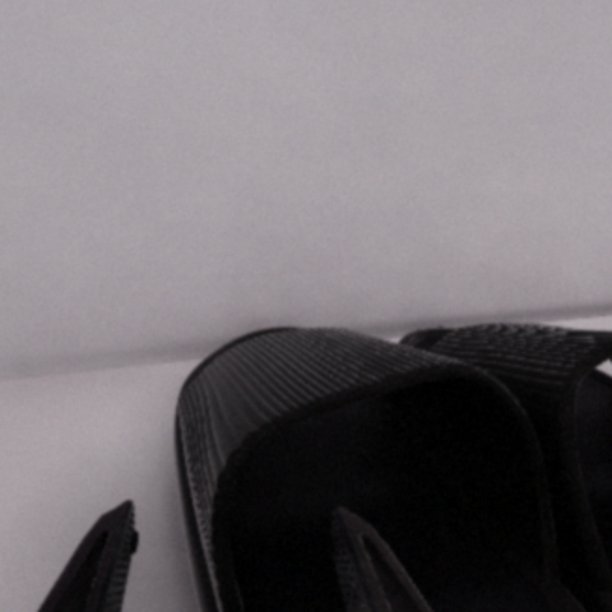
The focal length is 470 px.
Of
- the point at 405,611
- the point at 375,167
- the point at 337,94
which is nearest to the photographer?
the point at 405,611

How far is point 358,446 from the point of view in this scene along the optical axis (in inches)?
7.87

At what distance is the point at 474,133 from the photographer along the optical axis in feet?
0.918

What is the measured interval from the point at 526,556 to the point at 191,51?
0.735 ft

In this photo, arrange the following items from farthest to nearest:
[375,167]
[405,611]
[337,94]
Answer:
1. [375,167]
2. [337,94]
3. [405,611]

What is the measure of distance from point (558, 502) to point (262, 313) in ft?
0.515

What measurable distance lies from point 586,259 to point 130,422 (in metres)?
0.299

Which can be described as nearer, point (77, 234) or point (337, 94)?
point (77, 234)

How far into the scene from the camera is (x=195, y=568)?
0.472 ft

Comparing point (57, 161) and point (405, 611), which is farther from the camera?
point (57, 161)

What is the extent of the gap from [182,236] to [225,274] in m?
0.032

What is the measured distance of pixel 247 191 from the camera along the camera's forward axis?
0.243 m

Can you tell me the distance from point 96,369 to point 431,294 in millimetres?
201

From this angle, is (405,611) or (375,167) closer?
(405,611)

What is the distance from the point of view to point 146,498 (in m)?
0.179

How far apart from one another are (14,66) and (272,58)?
125mm

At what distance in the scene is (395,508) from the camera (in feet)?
0.567

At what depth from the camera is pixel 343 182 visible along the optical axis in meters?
0.261

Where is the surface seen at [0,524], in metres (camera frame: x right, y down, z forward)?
(-0.105, 0.072, 0.160)

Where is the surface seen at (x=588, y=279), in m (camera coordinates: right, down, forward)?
(0.177, -0.025, 0.350)

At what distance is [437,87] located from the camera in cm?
26.0

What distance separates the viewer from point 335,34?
0.228 m

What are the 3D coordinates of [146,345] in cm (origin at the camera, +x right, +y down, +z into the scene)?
(-8.9, 1.9, 25.5)
